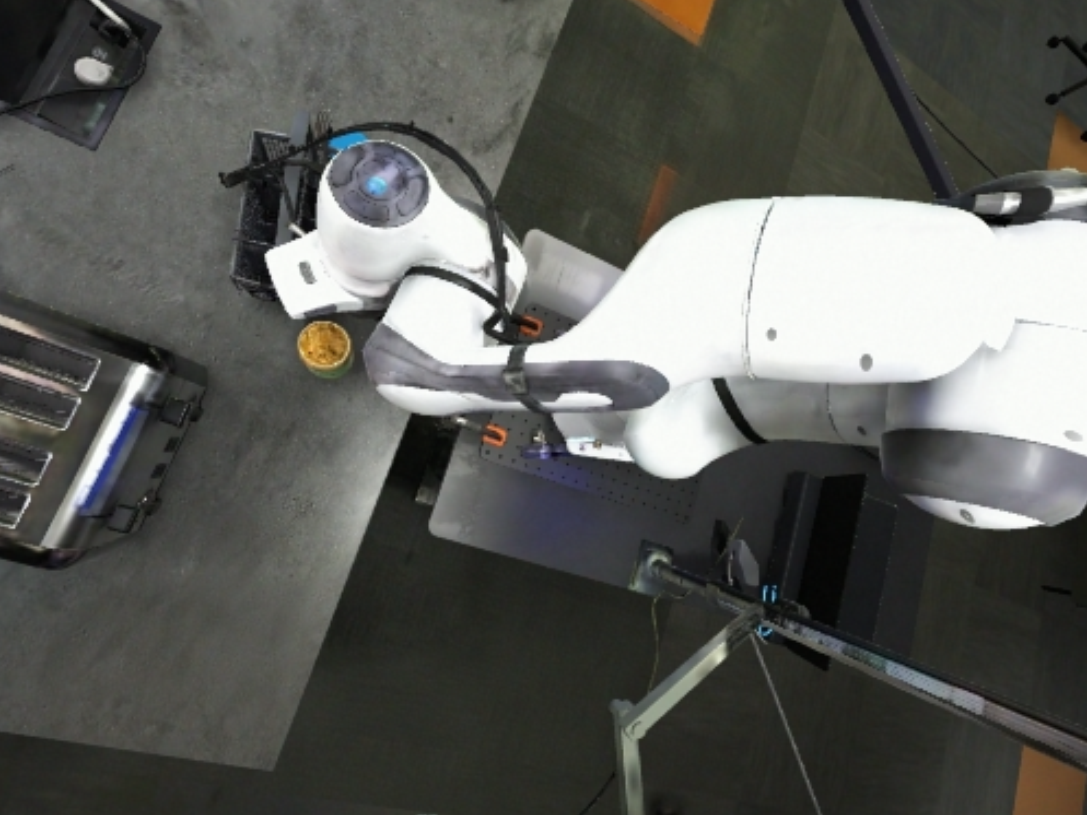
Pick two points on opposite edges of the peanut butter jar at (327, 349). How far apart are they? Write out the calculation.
Actual span ≈ 8.7 cm
Edge pixels: (305, 327), (348, 371)
Span in pixels = √((348 − 305)² + (371 − 327)²) = 62 px
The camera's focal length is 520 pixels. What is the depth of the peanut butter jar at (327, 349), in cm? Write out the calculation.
Depth = focal length × actual span / span in pixels = 520 × 8.7 / 62 = 73.0 cm
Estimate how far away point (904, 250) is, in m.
0.250
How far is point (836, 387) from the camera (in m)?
0.440
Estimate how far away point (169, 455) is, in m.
0.746
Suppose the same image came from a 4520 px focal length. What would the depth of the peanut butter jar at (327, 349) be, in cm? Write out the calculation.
Depth = focal length × actual span / span in pixels = 4520 × 8.7 / 62 = 634.3 cm
